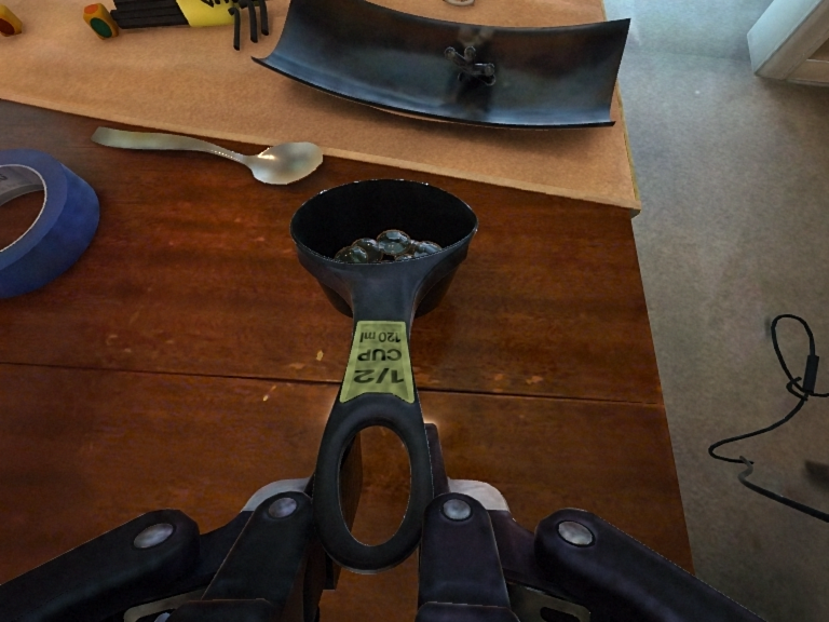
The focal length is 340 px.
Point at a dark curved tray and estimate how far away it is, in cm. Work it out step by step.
Position in the image: (580, 69)
Opposite edges: (270, 53), (617, 77)
Apparent size = sqrt((617 - 270)^2 + (77 - 53)^2) = 348 px
Real size: about 26.0 cm
Depth = focal length * real size / apparent size = 340 * 26.0 / 348 = 25.4 cm
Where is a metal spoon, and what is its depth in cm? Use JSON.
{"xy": [297, 164], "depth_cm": 25.6}
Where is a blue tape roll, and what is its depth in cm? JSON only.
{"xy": [27, 260], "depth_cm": 21.7}
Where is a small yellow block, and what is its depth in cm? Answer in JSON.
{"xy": [104, 26], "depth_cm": 31.1}
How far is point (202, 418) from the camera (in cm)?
19.9
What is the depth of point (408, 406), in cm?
7.6
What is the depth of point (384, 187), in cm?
18.4
